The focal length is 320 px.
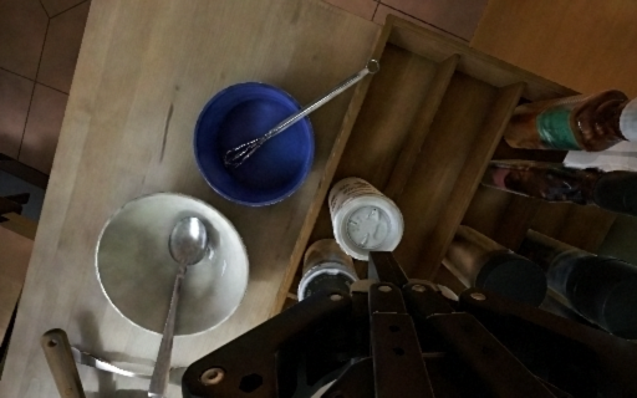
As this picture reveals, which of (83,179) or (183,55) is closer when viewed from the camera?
(183,55)

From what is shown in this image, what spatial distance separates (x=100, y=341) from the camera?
0.371 metres

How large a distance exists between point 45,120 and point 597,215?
64.13 inches

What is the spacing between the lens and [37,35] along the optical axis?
1.170 m

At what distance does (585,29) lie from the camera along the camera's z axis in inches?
46.26

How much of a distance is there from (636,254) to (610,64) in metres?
1.344

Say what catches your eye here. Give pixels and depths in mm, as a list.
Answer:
- spoon (189, 241): 335 mm
- reddish-brown bottle (592, 134): 221 mm
- dark glass container (509, 173): 277 mm
- white shaker can (362, 213): 225 mm
- jar (474, 250): 273 mm

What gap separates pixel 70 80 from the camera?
3.931 ft

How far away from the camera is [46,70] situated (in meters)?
1.191

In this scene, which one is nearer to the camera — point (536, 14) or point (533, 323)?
point (533, 323)

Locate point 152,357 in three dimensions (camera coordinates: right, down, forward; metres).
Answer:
(-0.194, 0.185, 0.375)

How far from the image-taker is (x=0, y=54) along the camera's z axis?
3.873 ft

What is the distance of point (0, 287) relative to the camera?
1.396 ft

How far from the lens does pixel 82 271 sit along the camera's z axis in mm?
355

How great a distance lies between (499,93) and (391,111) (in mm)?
103

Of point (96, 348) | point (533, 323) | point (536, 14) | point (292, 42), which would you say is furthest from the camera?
point (536, 14)

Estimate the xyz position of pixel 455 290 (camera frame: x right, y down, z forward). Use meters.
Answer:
(0.150, 0.100, 0.351)

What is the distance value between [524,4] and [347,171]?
1288 mm
